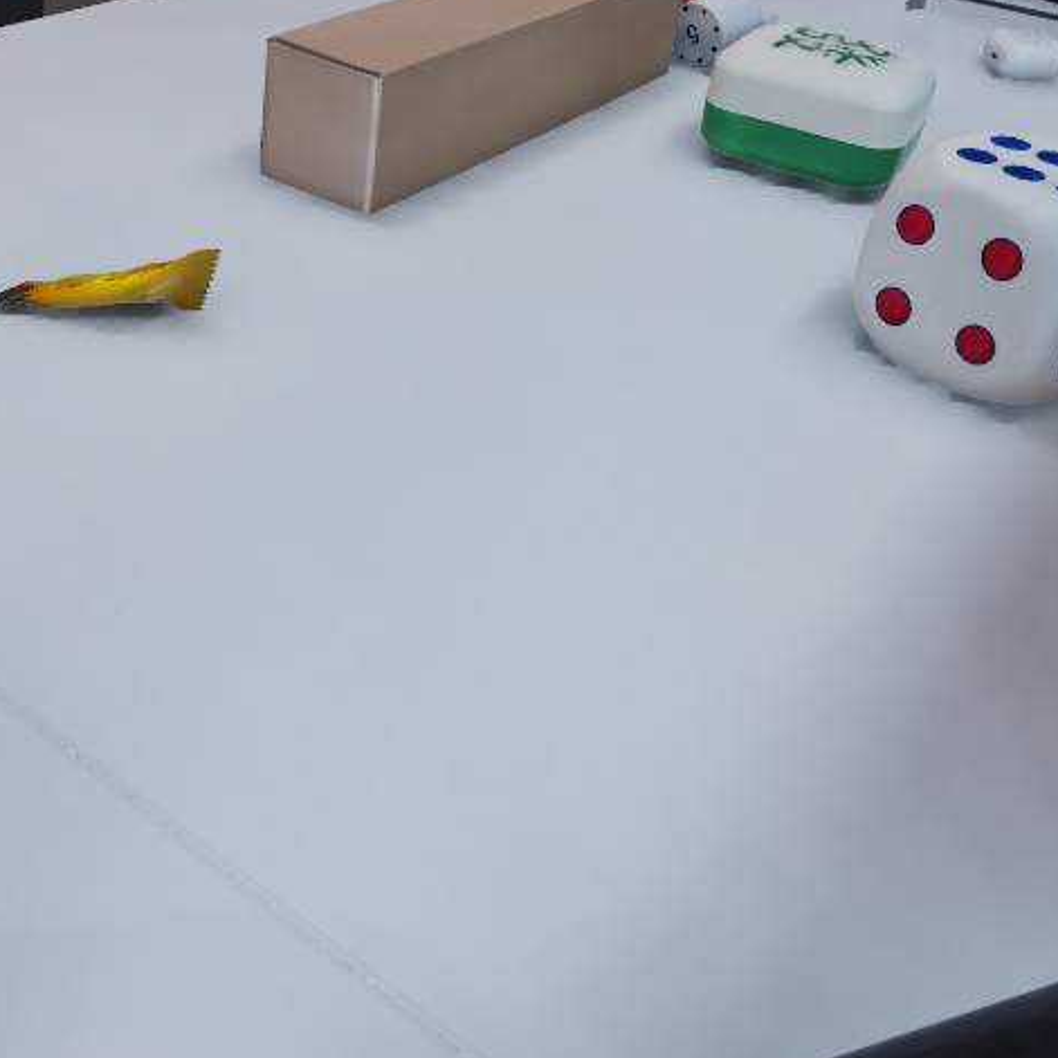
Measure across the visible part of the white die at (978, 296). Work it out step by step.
True size ≈ 10.6 cm
Opposite edges: (978, 130), (978, 397)
Apparent size = 397 - 130 = 267 px
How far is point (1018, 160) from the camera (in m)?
0.505
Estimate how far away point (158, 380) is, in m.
0.479
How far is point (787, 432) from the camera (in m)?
0.483
